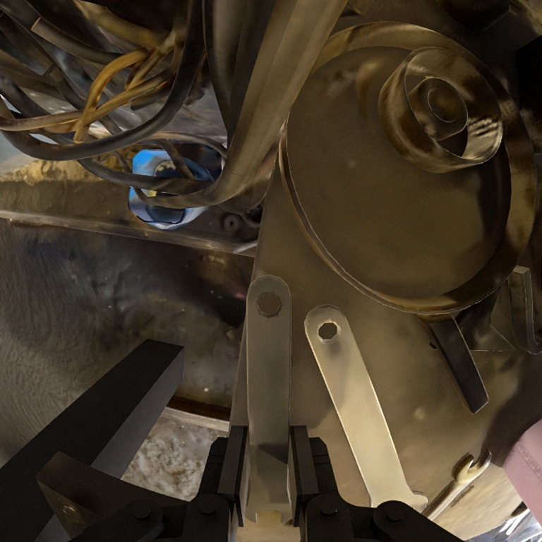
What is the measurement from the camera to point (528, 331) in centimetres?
8.6

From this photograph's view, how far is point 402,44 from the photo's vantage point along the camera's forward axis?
0.076 metres

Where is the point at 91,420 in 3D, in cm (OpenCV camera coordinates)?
(-37.8, 31.5, 45.0)

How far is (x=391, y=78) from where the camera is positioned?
0.071 metres

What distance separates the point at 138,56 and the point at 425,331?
0.778 ft

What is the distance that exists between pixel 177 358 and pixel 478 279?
0.900 meters

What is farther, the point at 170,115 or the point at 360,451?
the point at 170,115

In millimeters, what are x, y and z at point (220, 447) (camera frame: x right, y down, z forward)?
(-19, 66, 89)

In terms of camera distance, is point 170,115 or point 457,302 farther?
point 170,115

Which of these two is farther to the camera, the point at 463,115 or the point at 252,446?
the point at 252,446

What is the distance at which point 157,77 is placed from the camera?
0.159 metres

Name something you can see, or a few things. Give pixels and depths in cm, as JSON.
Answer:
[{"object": "small black bracket", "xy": [453, 351], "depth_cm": 8.8}, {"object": "large round metal ring", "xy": [398, 32], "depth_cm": 6.8}, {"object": "round metal hardware", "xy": [416, 142], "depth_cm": 7.2}, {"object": "grey flat wrench", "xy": [272, 459], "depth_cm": 9.9}]

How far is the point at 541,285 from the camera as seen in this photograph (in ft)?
0.302

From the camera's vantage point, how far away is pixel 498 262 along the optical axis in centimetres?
8.5

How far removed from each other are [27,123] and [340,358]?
0.748 ft

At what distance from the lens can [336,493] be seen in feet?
0.220

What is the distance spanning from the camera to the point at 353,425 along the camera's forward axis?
0.329 feet
